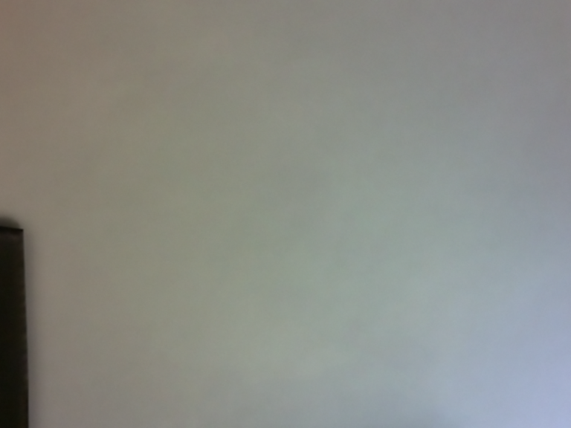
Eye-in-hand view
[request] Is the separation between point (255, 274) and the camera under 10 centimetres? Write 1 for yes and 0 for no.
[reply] 0
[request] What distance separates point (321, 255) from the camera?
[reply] 26.6 centimetres
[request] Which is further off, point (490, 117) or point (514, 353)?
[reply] point (514, 353)
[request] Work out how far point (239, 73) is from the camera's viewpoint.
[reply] 23.6 centimetres
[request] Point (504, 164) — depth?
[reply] 27.2 centimetres
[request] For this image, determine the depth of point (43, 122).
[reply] 22.7 centimetres
